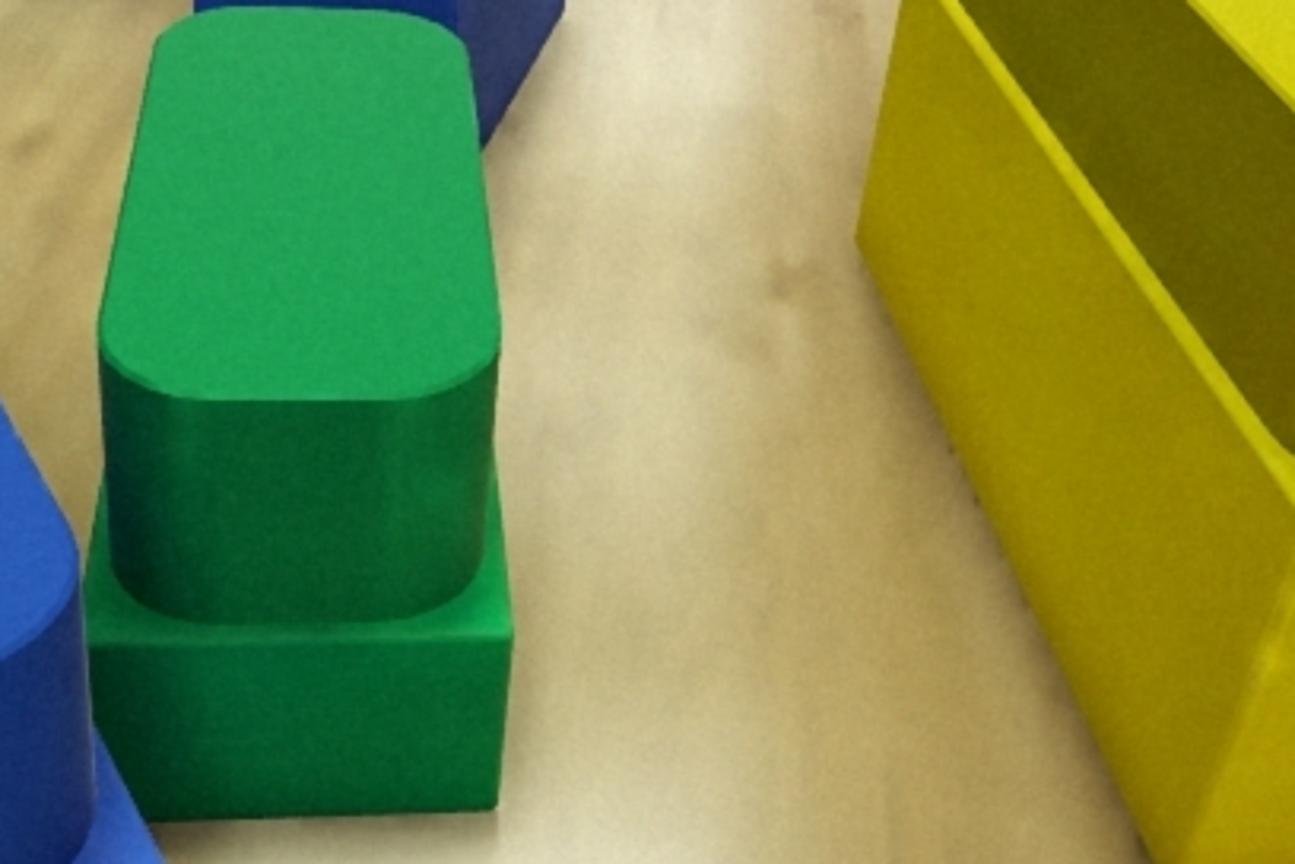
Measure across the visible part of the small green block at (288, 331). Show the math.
Actual size ~ 7.1 cm
Edge pixels: (278, 6), (304, 815)
Size in the image = sqrt((304 - 278)**2 + (815 - 6)**2) = 809 px
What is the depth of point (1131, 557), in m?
0.146
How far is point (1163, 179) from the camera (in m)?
0.145
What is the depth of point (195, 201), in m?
0.139
